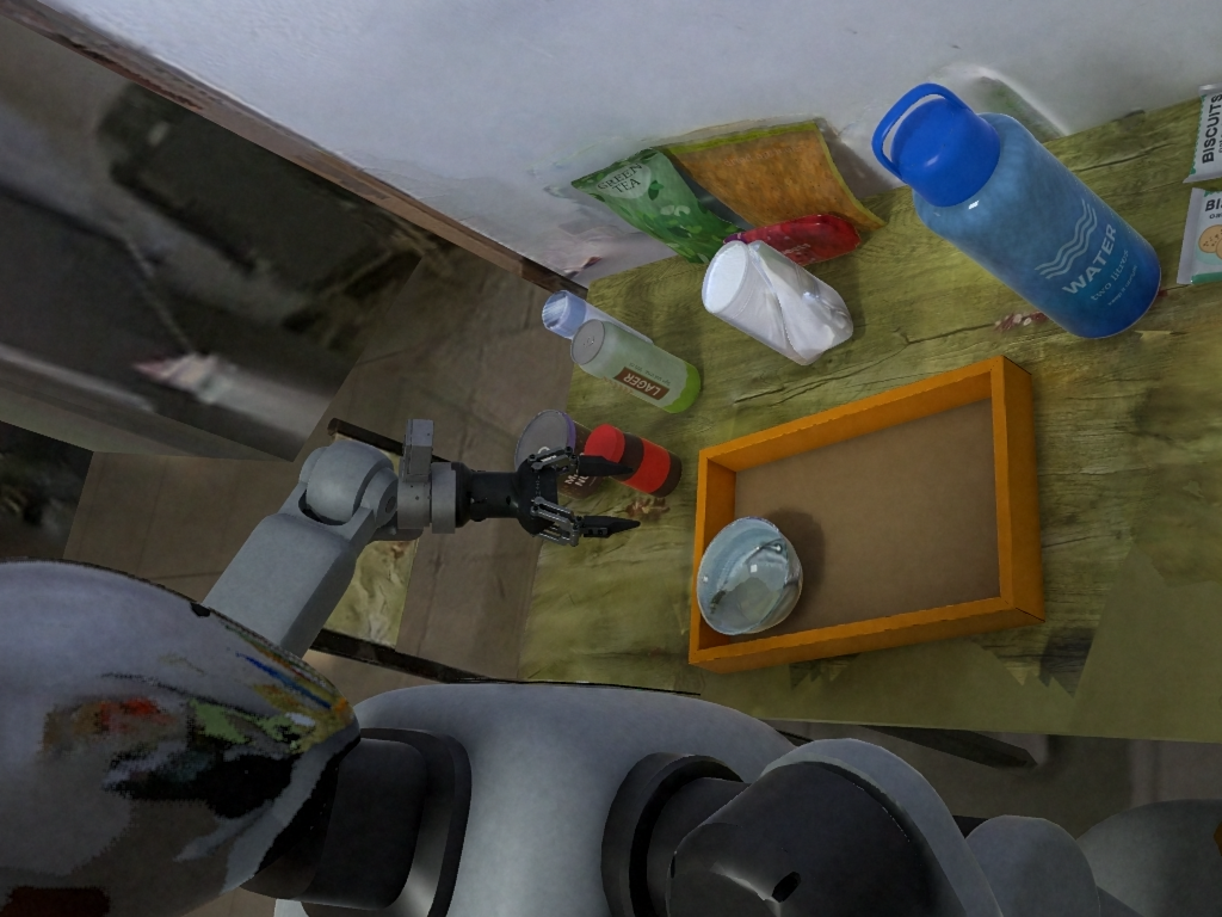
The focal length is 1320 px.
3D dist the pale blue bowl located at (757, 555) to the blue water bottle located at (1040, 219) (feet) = 1.6
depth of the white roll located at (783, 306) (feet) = 4.5
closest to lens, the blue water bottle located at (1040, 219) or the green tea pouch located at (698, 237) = blue water bottle
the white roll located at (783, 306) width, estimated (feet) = 0.3
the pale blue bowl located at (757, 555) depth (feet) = 4.6
